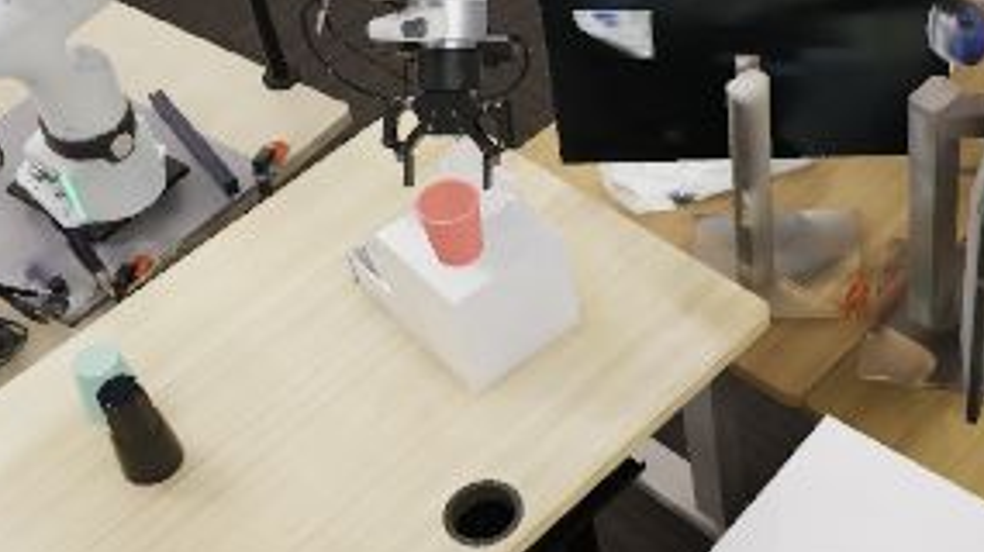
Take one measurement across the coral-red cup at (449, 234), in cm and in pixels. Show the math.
Physical span ≈ 10.5 cm
Edge pixels: (444, 179), (453, 269)
Span in pixels = √((453 - 444)² + (269 - 179)²) = 90 px
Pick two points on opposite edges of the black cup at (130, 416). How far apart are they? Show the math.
Physical span ≈ 14.1 cm
Edge pixels: (110, 376), (162, 479)
Span in pixels = √((162 - 110)² + (479 - 376)²) = 115 px
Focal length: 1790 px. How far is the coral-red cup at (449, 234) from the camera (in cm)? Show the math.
Distance = focal length · physical span / span in pixels = 1790 · 10.5 / 90 = 208.8 cm
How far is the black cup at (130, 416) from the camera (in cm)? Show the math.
Distance = focal length · physical span / span in pixels = 1790 · 14.1 / 115 = 219.5 cm
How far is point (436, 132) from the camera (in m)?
2.06
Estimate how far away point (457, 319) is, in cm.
208.4
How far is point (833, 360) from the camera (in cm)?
240.7
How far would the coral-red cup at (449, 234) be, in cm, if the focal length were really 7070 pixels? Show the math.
Distance = focal length · physical span / span in pixels = 7070 · 10.5 / 90 = 824.8 cm
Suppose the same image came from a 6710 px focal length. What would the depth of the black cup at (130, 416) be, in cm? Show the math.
Distance = focal length · physical span / span in pixels = 6710 · 14.1 / 115 = 822.7 cm
